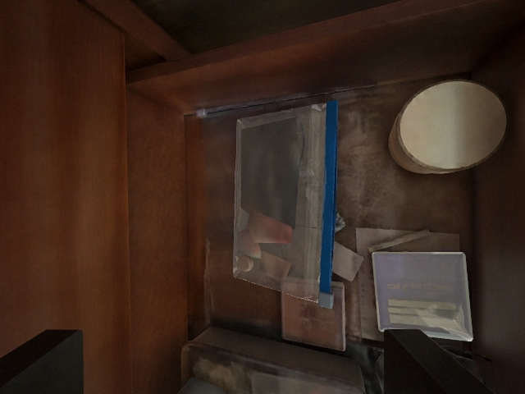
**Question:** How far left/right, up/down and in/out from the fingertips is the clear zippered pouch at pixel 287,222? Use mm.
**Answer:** Right by 33mm / up by 16mm / forward by 174mm

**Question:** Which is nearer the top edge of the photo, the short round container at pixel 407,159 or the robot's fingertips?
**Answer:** The short round container at pixel 407,159

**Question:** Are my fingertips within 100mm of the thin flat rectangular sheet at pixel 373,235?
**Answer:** No

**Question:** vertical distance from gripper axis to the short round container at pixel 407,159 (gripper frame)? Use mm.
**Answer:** Up by 72mm

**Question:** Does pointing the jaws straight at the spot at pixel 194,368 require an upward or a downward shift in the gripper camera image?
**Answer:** Down

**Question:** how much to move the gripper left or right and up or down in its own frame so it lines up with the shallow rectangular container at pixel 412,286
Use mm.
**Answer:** Right by 148mm / down by 43mm

